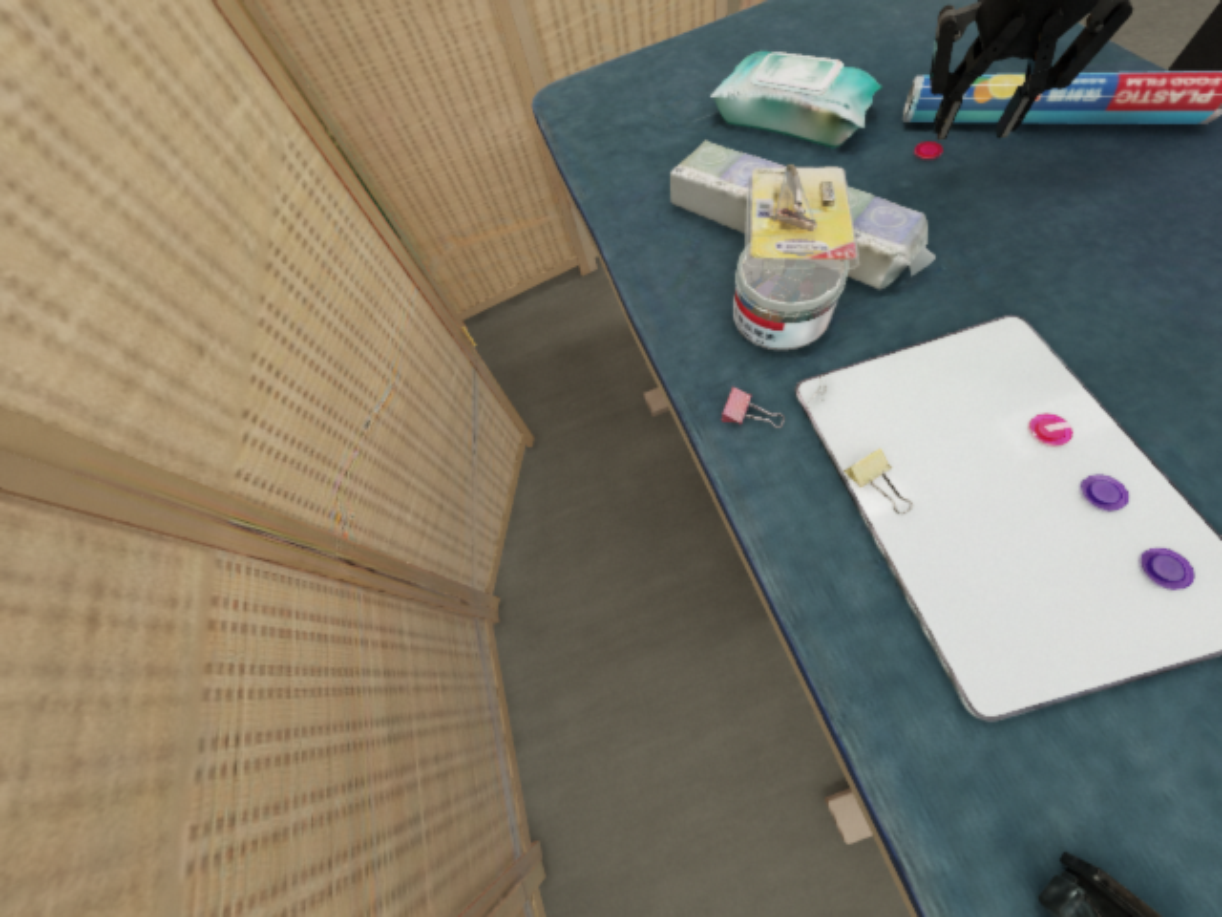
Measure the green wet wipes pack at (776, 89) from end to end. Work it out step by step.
Actual size ≈ 18.4 cm
Endpoints: (727, 78), (864, 111)
Size in the image = √((864 - 727)² + (111 - 78)²) = 141 px
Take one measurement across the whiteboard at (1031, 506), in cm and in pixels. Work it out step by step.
Actual size ≈ 23.1 cm
Endpoints: (895, 581), (1141, 447)
Size in the image = √((1141 - 895)² + (581 - 447)²) = 280 px
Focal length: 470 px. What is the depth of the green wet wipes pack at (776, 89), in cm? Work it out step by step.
Depth = focal length × actual size / size in the image = 470 × 18.4 / 141 = 61.3 cm
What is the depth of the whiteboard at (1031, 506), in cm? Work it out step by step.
Depth = focal length × actual size / size in the image = 470 × 23.1 / 280 = 38.8 cm
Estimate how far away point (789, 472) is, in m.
0.424
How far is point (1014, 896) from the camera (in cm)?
28.7
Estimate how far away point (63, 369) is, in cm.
37.1
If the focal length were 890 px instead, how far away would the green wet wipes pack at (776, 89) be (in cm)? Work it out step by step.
Depth = focal length × actual size / size in the image = 890 × 18.4 / 141 = 116.1 cm
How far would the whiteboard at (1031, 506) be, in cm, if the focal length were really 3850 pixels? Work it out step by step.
Depth = focal length × actual size / size in the image = 3850 × 23.1 / 280 = 317.6 cm
